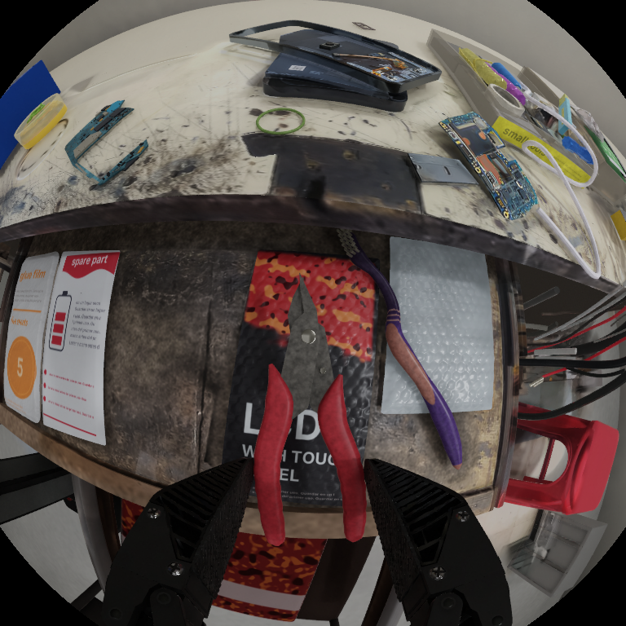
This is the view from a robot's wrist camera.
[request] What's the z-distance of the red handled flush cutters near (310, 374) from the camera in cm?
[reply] 11.9
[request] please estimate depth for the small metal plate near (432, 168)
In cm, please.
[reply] 11.2
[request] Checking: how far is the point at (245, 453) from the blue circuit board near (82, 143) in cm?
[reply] 25.1
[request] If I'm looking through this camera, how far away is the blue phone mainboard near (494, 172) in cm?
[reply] 11.0
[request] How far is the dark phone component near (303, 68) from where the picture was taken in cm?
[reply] 11.7
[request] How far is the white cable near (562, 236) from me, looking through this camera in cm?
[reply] 10.8
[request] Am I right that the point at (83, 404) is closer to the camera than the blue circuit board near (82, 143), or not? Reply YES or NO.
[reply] NO
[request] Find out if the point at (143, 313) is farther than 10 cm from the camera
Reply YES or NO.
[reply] YES
